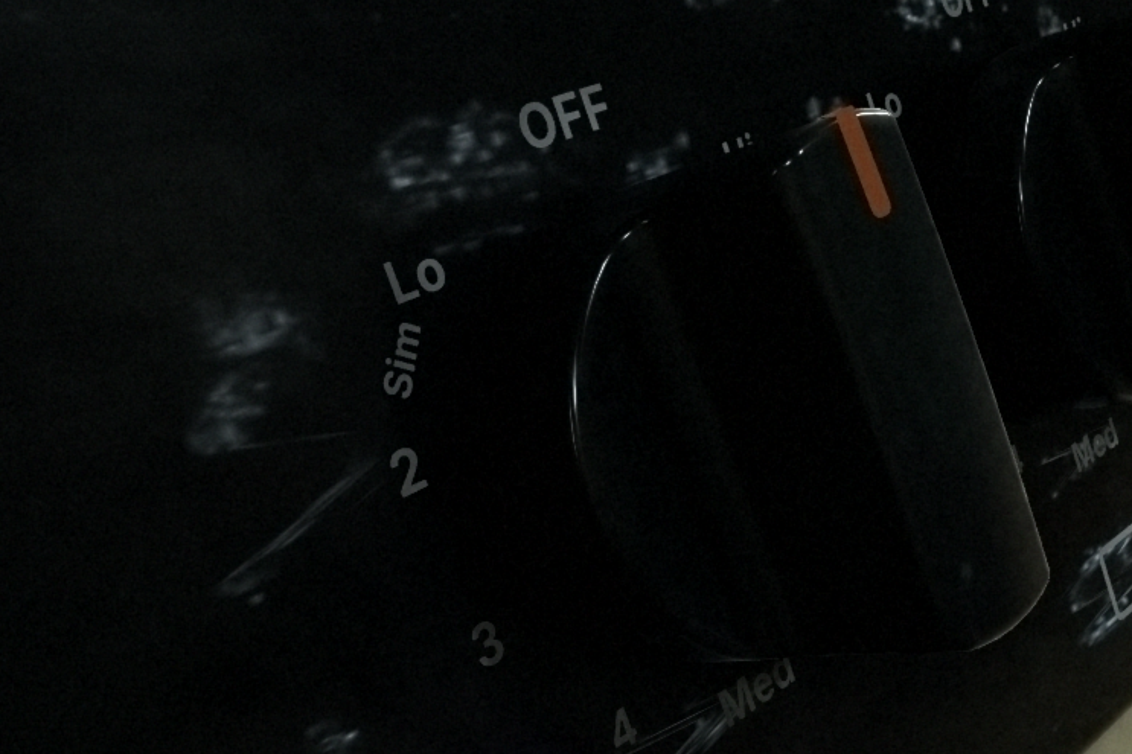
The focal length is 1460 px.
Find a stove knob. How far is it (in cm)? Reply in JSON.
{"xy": [658, 463], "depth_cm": 13.2}
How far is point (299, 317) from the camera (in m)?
0.128
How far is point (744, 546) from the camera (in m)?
0.136
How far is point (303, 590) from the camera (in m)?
0.126
